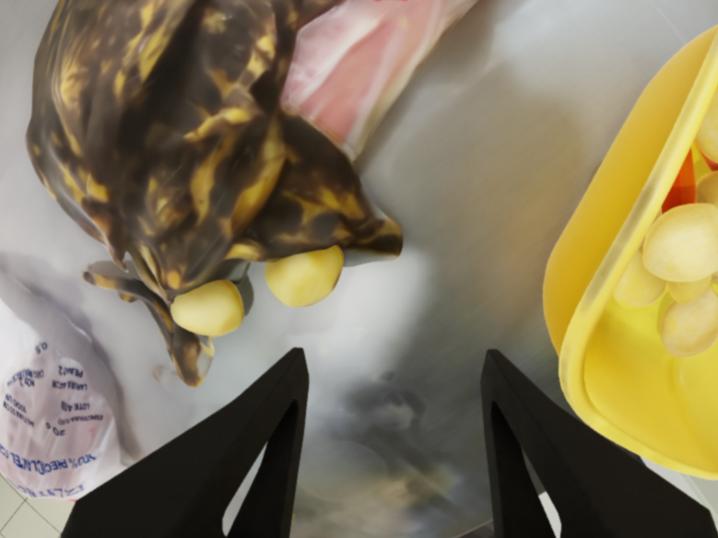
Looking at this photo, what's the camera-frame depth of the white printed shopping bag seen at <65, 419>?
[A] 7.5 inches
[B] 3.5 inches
A
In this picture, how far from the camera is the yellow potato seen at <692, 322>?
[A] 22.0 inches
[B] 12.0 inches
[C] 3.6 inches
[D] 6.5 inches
D
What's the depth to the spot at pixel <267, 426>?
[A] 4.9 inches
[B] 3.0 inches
B
